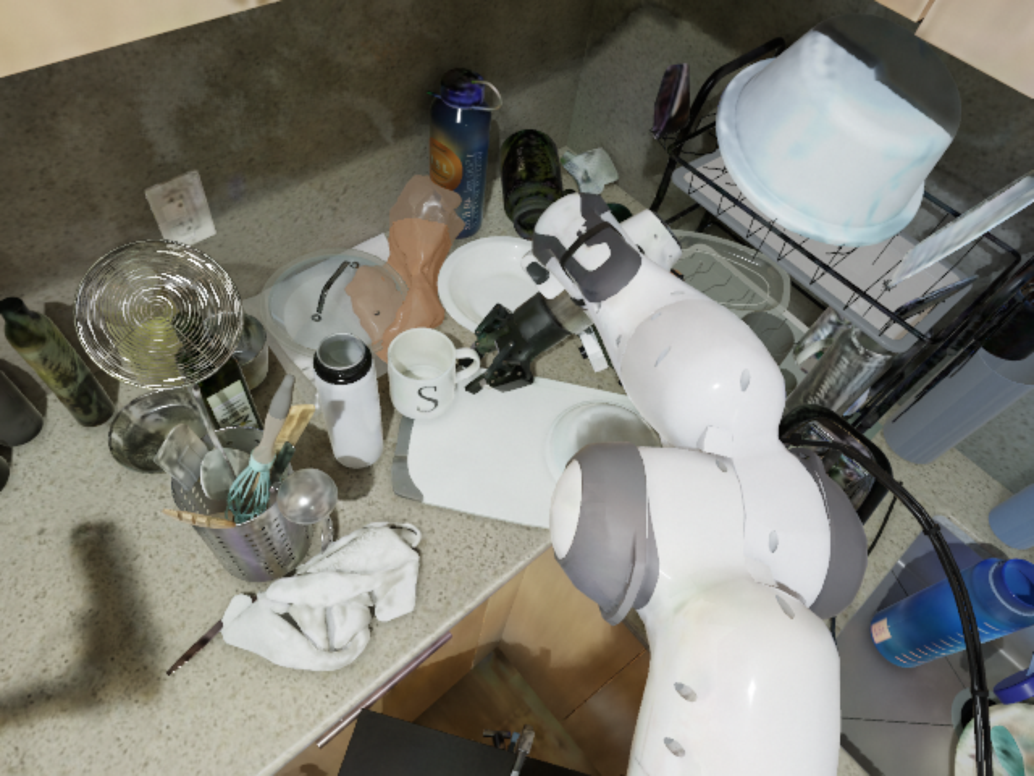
1. Work out whether the white cup at (420, 366) or the dish rack at (829, 278) is the more distant one.
white cup
2. what depth is the white cloth at (338, 602) at
[mm] Just the number.
767
3. How wide is the white plastic tub at (836, 126), in mm? Just the number.
253
4. Check whether the white cup at (420, 366) measures more than 57 mm from side to side. Answer yes or no.
yes
